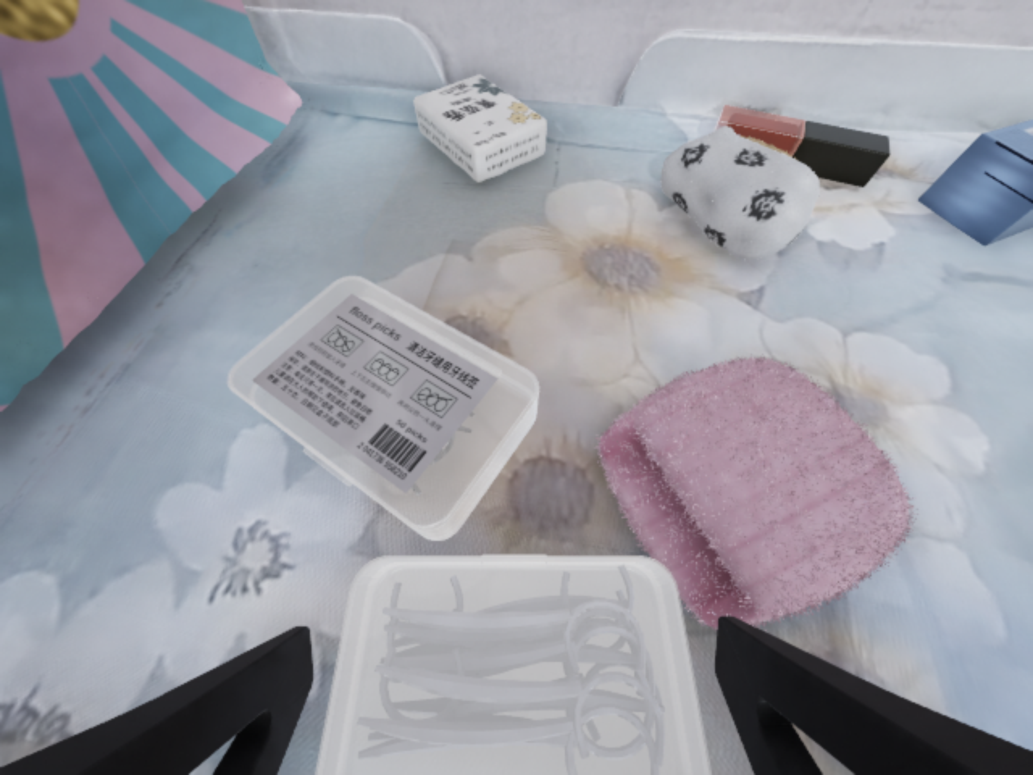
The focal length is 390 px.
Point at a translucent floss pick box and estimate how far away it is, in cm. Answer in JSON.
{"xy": [373, 359], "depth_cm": 12.8}
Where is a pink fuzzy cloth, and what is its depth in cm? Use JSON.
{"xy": [725, 502], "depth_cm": 10.0}
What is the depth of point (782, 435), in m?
0.108
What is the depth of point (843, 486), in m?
0.102
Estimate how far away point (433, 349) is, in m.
0.130
